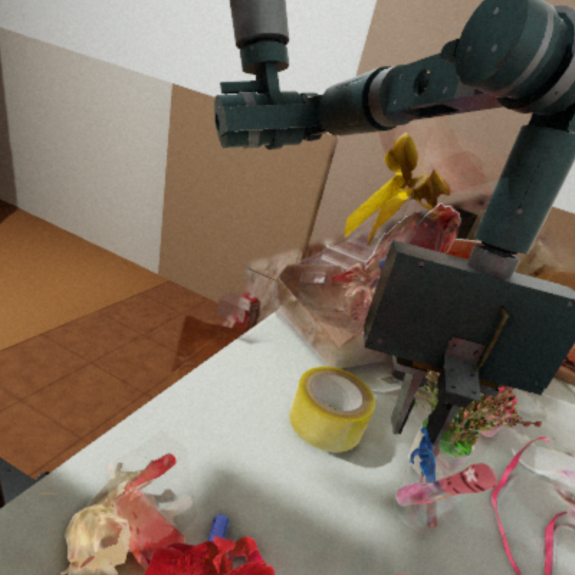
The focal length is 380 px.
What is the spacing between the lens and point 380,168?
1.767 metres

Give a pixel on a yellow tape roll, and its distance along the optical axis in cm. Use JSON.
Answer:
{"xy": [350, 414], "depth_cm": 51.0}

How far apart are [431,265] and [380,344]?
0.075m

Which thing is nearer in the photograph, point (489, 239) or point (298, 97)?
point (489, 239)

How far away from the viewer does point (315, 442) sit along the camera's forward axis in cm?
52.0

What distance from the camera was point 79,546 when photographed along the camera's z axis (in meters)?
0.331

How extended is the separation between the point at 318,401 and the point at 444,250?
1.069 feet

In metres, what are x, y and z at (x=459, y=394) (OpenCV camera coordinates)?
(0.129, 0.082, 0.270)

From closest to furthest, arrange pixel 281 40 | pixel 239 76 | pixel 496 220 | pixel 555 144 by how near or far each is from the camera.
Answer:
pixel 555 144 → pixel 496 220 → pixel 281 40 → pixel 239 76

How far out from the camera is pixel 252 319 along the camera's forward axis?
2.212 meters

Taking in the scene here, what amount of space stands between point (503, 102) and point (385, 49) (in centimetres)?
163.8

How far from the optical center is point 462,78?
0.753ft

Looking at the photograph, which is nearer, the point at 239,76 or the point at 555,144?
the point at 555,144

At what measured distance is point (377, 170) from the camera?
5.821 feet

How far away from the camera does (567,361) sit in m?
0.921

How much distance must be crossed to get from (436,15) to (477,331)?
5.501 ft

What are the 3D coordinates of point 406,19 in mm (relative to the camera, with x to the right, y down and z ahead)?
(475, -1024, 1572)

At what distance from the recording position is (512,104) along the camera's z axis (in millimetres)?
241
